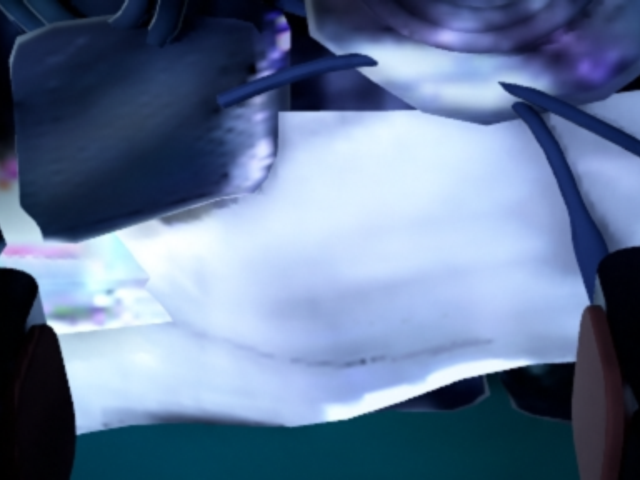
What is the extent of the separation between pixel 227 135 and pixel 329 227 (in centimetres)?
3.8

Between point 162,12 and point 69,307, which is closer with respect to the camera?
point 162,12

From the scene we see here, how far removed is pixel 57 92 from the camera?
0.223 metres

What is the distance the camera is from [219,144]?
23.4cm

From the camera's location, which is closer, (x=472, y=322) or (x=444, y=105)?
(x=444, y=105)

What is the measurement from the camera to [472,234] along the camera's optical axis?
0.250 meters

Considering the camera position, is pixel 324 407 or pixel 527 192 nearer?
pixel 527 192

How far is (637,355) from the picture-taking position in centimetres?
13.9

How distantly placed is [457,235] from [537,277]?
2.7 cm

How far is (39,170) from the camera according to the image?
0.230 meters

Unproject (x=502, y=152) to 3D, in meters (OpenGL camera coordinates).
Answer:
(0.047, 0.023, -0.241)

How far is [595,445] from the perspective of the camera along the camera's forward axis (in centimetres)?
14.5

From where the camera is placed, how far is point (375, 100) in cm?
26.6

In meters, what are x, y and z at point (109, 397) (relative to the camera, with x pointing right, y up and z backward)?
(-0.069, -0.052, -0.307)

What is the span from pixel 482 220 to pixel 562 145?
2.8 centimetres

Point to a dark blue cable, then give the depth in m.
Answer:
[585, 244], 0.236 m

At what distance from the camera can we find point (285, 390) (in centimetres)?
27.8

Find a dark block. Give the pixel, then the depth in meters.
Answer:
(80, 110), 0.225 meters

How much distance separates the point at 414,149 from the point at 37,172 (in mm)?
95
